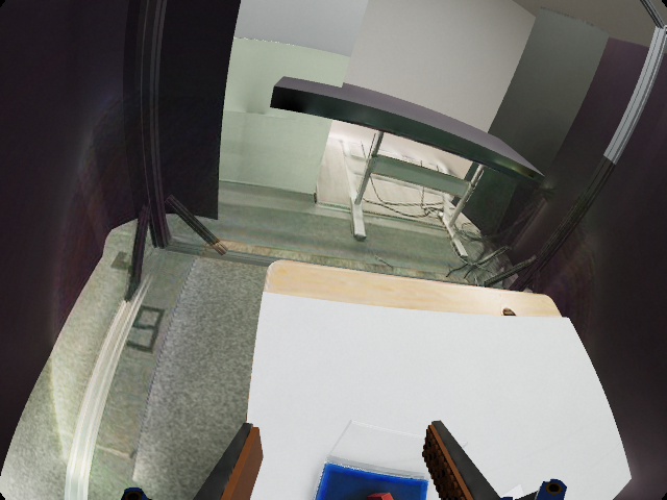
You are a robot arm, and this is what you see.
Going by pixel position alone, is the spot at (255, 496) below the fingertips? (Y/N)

Y.

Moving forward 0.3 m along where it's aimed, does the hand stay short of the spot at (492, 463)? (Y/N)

N

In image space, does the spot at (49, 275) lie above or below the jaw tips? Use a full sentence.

The spot at (49, 275) appears above the jaw tips in the 2D image.

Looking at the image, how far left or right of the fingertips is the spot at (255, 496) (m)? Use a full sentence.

Seen from the wrist camera, the spot at (255, 496) is offset from the fingertips by 0.089 m to the left.

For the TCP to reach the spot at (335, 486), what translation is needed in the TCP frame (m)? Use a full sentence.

My fingers reach the spot at (335, 486) once I move 0.003 m to the left, 0.173 m down and 0.109 m forward.

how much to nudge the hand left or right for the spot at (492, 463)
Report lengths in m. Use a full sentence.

Centering the tool tip on the spot at (492, 463) calls for a sideways translation of 0.229 m to the right.

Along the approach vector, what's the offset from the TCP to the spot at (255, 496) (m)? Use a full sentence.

The along-axis distance from the fingertips to the spot at (255, 496) works out to 0.093 m.

